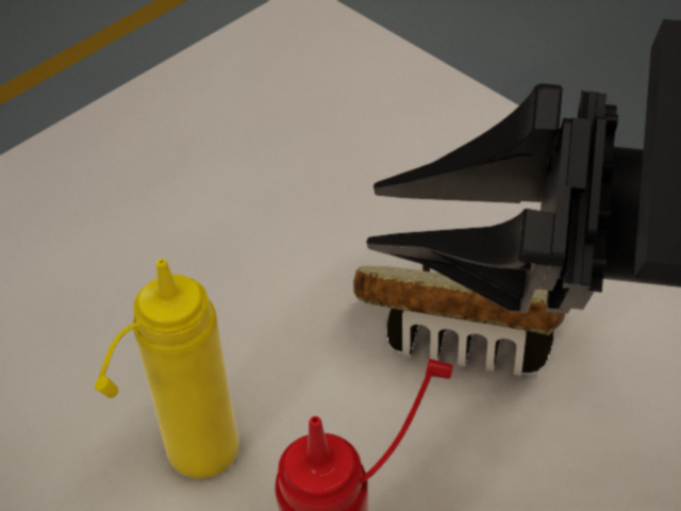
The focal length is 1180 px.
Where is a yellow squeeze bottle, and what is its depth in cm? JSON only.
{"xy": [183, 409], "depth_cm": 69.7}
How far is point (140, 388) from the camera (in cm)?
80.6
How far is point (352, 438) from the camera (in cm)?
77.1
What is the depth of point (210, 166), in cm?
95.5
